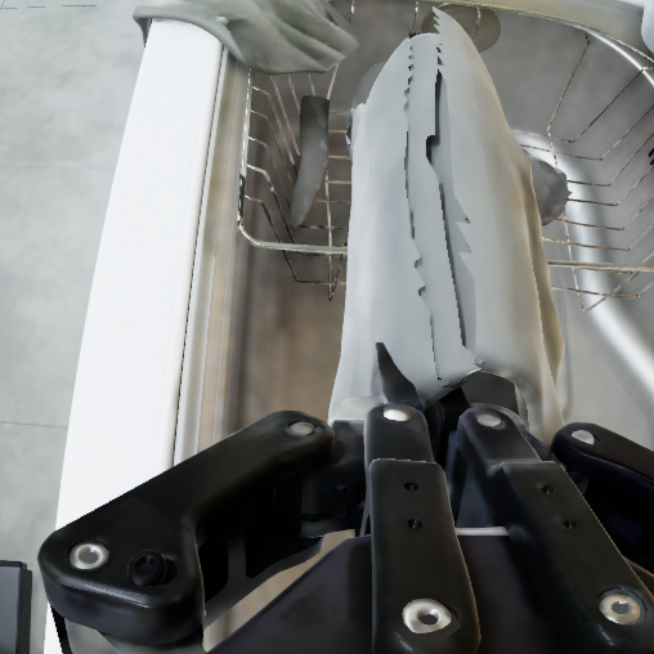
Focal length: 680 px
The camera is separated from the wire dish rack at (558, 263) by 0.448 m.
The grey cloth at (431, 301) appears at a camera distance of 0.147 m.
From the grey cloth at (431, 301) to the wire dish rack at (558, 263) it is 0.332 m.
